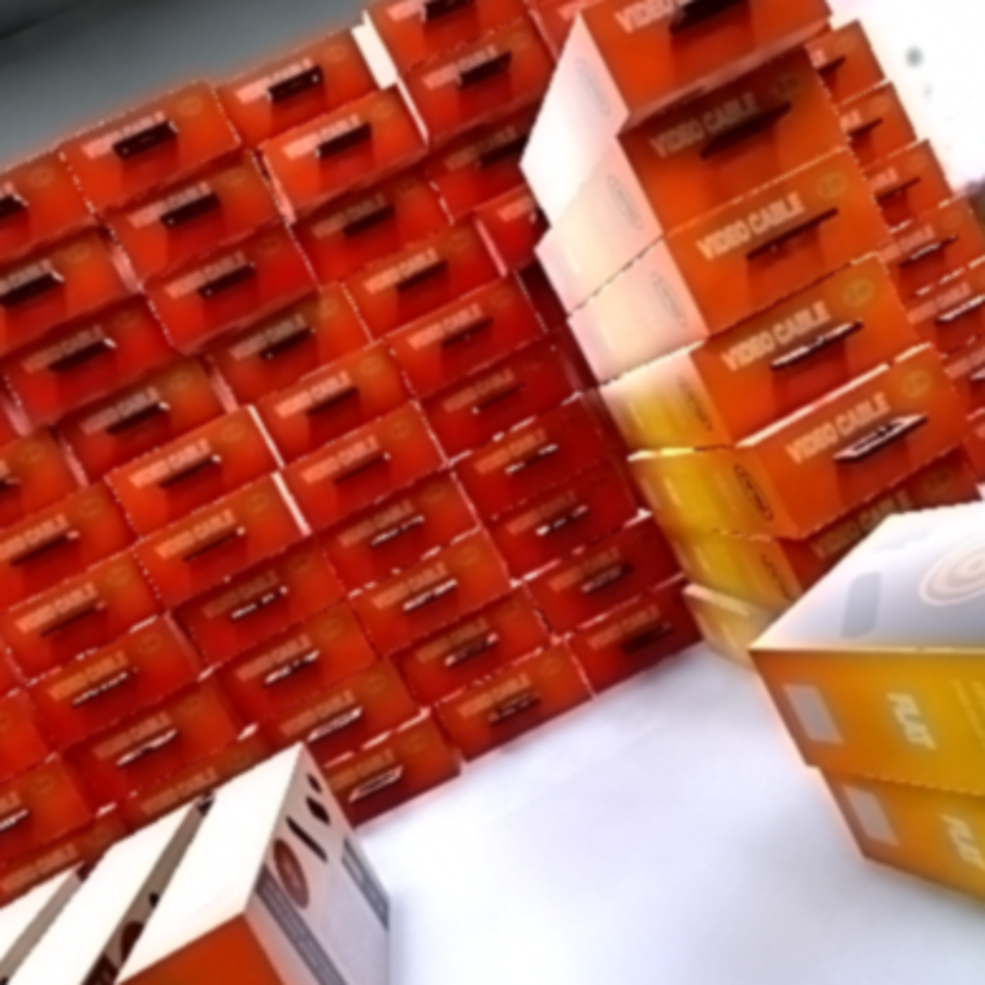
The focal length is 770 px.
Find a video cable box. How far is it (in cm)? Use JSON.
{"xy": [839, 472], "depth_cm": 33.3}
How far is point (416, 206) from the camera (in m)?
0.516
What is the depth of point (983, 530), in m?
0.254
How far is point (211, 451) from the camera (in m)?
0.492
